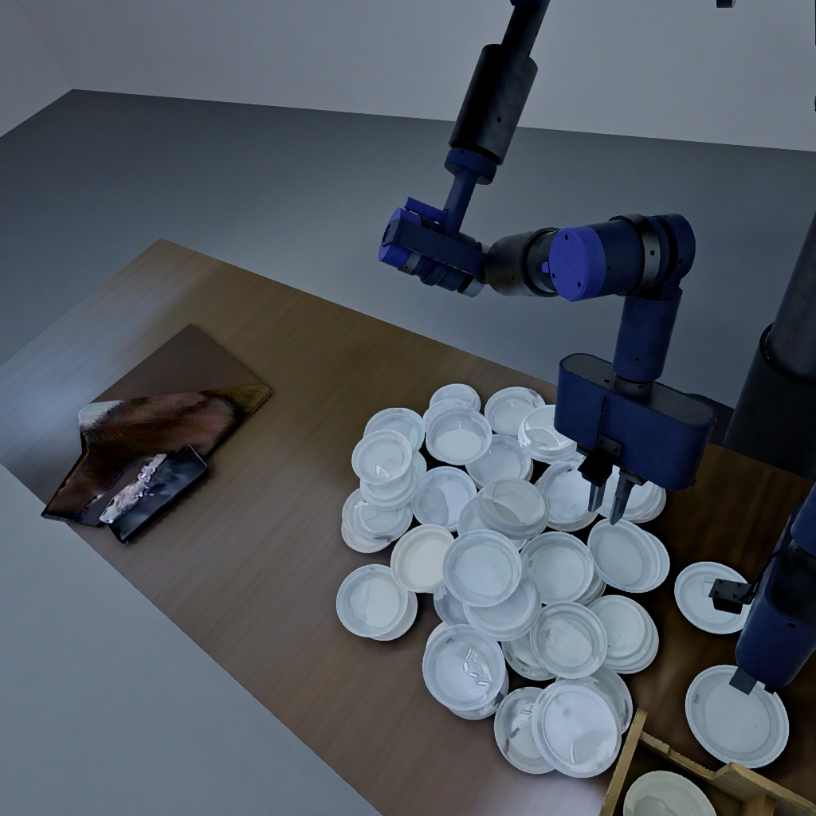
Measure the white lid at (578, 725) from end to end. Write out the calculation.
Physical size ~ 8.8 cm
Opposite edges: (545, 759), (607, 697)
Size in the image = sqrt((607 - 545)**2 + (759 - 697)**2) = 88 px
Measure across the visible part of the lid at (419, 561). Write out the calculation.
Physical size ~ 8.8 cm
Opposite edges: (413, 592), (428, 524)
Size in the image = sqrt((428 - 413)**2 + (592 - 524)**2) = 70 px
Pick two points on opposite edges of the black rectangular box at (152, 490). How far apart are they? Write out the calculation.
Physical size ~ 7.7 cm
Opposite edges: (138, 474), (168, 509)
Size in the image = sqrt((168 - 138)**2 + (509 - 474)**2) = 46 px
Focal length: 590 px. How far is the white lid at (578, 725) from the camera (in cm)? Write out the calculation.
Distance = focal length * physical size / size in the image = 590 * 8.8 / 88 = 59.0 cm
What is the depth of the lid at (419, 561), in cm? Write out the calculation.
Distance = focal length * physical size / size in the image = 590 * 8.8 / 70 = 74.2 cm
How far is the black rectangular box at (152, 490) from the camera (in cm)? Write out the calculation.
Distance = focal length * physical size / size in the image = 590 * 7.7 / 46 = 98.8 cm
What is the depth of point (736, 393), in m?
2.027
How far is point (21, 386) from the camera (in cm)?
120.0
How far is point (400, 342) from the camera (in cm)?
104.1
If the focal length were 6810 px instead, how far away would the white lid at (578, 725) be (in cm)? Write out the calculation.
Distance = focal length * physical size / size in the image = 6810 * 8.8 / 88 = 681.0 cm
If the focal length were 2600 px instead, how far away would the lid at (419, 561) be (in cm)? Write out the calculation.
Distance = focal length * physical size / size in the image = 2600 * 8.8 / 70 = 326.9 cm
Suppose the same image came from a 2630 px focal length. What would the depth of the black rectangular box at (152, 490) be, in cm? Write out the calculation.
Distance = focal length * physical size / size in the image = 2630 * 7.7 / 46 = 440.2 cm
